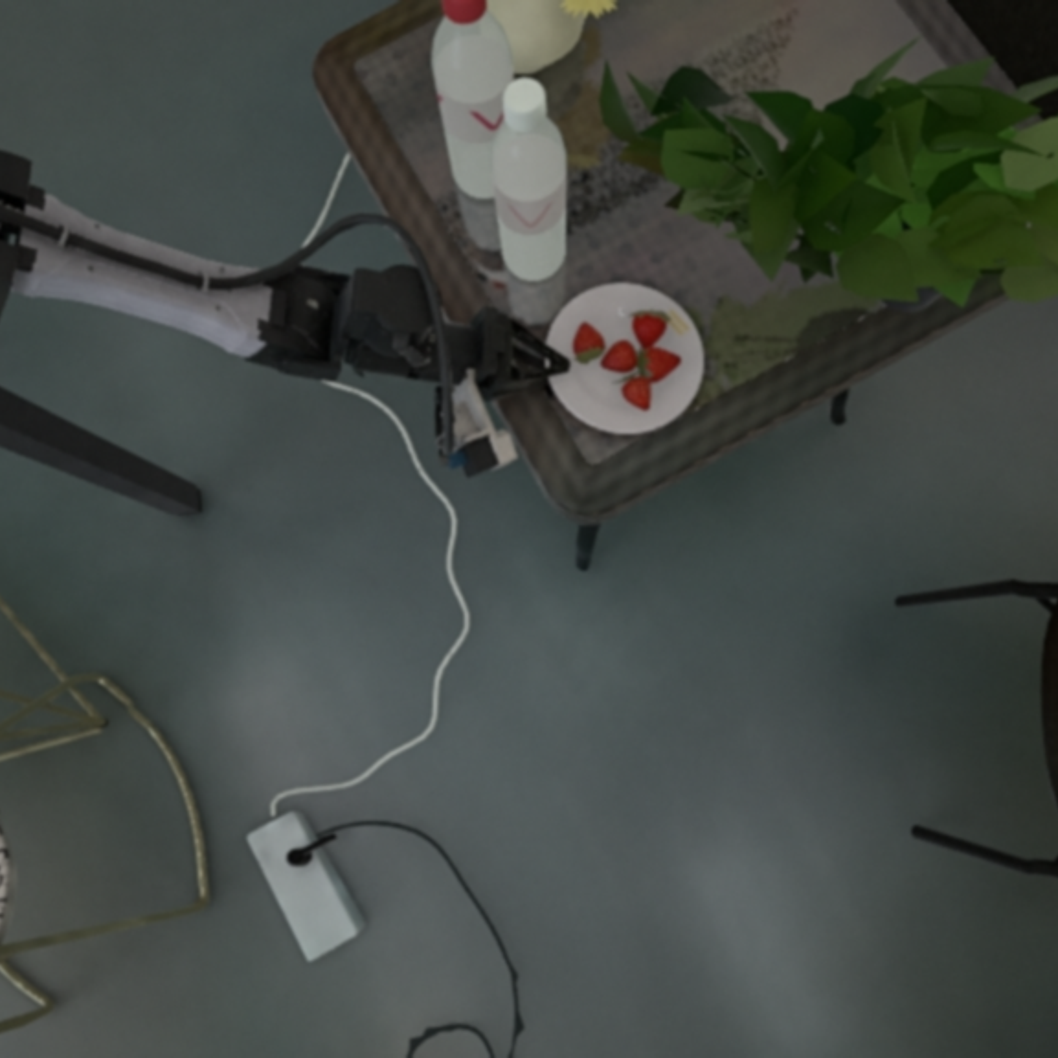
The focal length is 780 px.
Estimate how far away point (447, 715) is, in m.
1.40
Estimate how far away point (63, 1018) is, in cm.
135.2
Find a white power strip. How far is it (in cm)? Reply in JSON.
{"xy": [337, 919], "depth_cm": 131.2}
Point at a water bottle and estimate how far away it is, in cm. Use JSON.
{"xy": [524, 158], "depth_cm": 63.0}
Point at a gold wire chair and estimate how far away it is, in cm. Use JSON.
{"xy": [0, 954], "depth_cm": 92.0}
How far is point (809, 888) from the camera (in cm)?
130.2
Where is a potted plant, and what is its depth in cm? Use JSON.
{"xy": [895, 184], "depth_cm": 53.4}
